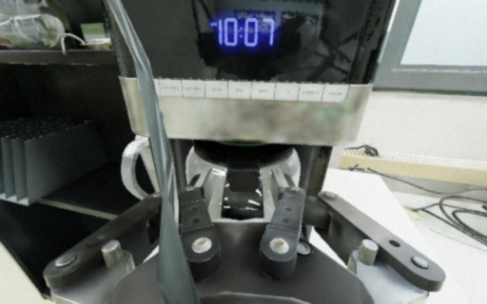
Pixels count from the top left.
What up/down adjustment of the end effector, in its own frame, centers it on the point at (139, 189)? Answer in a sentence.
The gripper's vertical error to the point at (139, 189), expressed in its own frame, is 5.5 inches down.
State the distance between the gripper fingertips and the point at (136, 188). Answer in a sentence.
Distance from the claw tips to the point at (136, 188) is estimated at 14.3 inches.
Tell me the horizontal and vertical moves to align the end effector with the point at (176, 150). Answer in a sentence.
Along its own axes, the gripper should go toward the point at (176, 150) by 3.2 inches left and 0.1 inches up.
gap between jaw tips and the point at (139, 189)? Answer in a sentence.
Measured from the fingertips, the point at (139, 189) is 14.4 inches away.
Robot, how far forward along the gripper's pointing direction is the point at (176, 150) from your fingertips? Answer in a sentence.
The approach-axis offset between the TCP and the point at (176, 150) is 2.8 inches.
